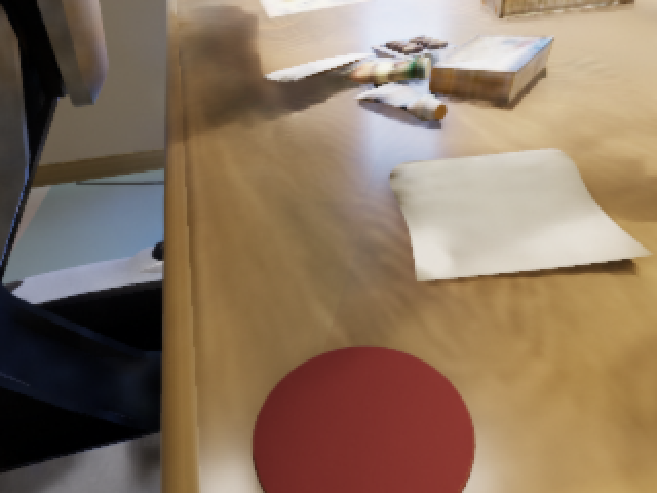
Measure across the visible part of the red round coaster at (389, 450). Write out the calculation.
Actual span ≈ 8.8 cm
Opposite edges: (252, 445), (476, 445)
Span in pixels = 476 - 252 = 224 px
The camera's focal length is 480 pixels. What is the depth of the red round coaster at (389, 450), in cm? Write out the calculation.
Depth = focal length · actual span / span in pixels = 480 · 8.8 / 224 = 18.9 cm
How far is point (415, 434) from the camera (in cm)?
19.1
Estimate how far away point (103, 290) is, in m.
0.805
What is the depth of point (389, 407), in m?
0.201
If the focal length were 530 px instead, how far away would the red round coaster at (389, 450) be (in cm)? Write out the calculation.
Depth = focal length · actual span / span in pixels = 530 · 8.8 / 224 = 20.8 cm
